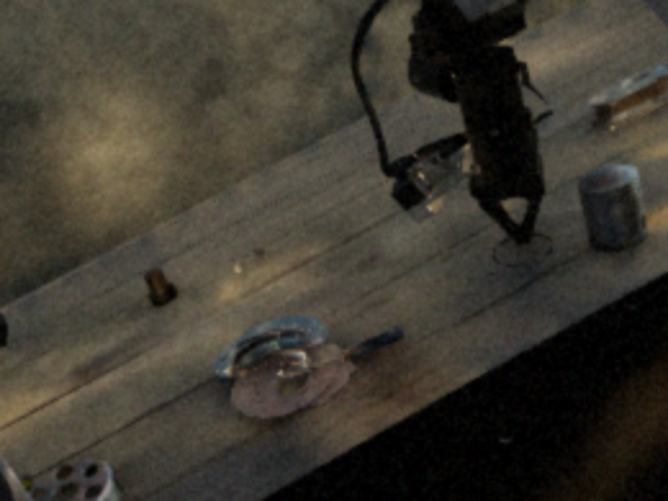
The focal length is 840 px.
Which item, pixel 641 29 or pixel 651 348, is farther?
pixel 641 29

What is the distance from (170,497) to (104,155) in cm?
133.5

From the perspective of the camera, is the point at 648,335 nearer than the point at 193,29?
Yes

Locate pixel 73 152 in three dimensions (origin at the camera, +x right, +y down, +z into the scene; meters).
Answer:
(-0.603, -0.228, 1.906)

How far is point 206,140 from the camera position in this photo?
2.04 m

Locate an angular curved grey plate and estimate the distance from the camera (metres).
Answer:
[291, 327], 0.881 metres

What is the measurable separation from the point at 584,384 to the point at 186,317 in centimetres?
47.0

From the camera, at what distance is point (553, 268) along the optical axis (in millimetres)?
882

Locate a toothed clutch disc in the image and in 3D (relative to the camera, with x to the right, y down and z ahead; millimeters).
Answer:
(240, 399), at (-94, 150, 834)

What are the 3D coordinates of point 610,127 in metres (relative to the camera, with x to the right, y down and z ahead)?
(0.331, -0.147, 1.106)

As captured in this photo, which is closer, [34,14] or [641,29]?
[641,29]

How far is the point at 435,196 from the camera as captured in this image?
891 millimetres

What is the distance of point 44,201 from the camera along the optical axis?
1.91m

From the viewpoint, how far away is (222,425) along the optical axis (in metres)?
0.82

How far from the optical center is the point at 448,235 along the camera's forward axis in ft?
3.31

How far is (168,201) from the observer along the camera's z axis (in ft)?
6.70

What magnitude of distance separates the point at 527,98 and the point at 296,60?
3.005 ft

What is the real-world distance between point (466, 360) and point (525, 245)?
0.641ft

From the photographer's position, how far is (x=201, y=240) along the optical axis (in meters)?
1.24

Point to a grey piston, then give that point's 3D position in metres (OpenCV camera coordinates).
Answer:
(617, 204), at (0.262, -0.041, 0.845)
